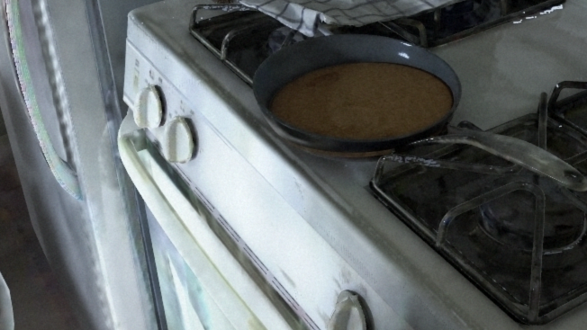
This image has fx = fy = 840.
Report the depth value at pixel (x=449, y=287). [millimetres] Answer in JSON.
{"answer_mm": 665}

Give me the range from the camera to the frying pan at (x=338, y=48). [millimetres] Answer in JSON.
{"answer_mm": 918}

How far does the camera sit from the burner knob at (x=177, y=130) in millimetres? Answer in JSON.
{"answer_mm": 951}

I want to know how far the grate at (x=437, y=22) is from the camera. [millimetres] Answer in JSON.
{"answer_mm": 984}

Is pixel (x=287, y=124) farther from the camera than pixel (x=67, y=229), or is it the other way around? Answer in JSON.
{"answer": "pixel (x=67, y=229)"}

Tell me: pixel (x=340, y=142) or pixel (x=208, y=222), which is nearer the camera? Answer in JSON.
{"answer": "pixel (x=340, y=142)"}

What's the length of the vector from the burner knob at (x=177, y=130) to pixel (x=186, y=91) in millimetres? Answer in JSON.
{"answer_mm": 47}

